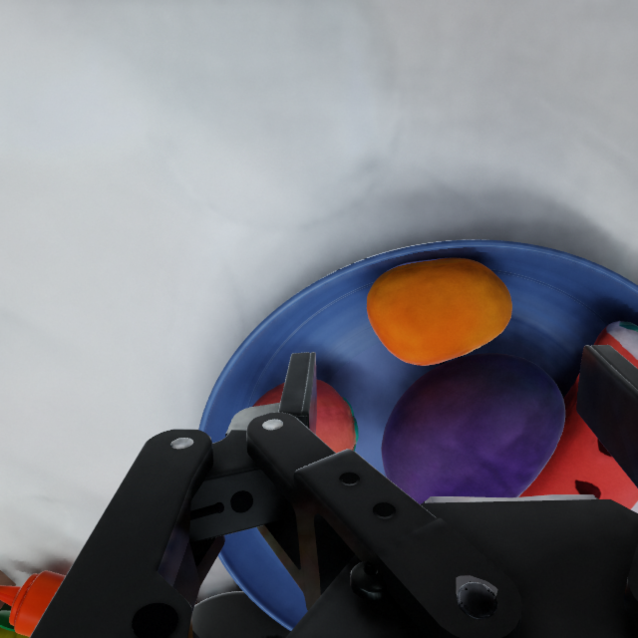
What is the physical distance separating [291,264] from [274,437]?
16.0 centimetres

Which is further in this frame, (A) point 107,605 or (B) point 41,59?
(B) point 41,59

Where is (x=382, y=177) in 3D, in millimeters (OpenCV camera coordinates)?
(29, -64, 246)

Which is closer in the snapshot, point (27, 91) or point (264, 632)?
point (27, 91)

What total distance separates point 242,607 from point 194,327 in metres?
0.174

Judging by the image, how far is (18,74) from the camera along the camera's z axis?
239mm

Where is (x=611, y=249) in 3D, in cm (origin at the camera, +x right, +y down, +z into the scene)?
(13.6, -3.2, 25.2)

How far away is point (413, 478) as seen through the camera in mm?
232

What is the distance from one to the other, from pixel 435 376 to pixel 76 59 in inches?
8.21

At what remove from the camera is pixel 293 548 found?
11.0cm

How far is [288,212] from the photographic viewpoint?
25.4 cm

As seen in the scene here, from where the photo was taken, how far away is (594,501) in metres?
0.093

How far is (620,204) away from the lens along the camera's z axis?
24.5 centimetres

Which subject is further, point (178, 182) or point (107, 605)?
point (178, 182)

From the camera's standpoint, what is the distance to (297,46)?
0.229m

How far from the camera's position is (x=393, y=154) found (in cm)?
24.2

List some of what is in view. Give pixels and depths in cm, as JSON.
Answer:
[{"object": "orange toy fruit", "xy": [435, 330], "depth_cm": 21.3}]
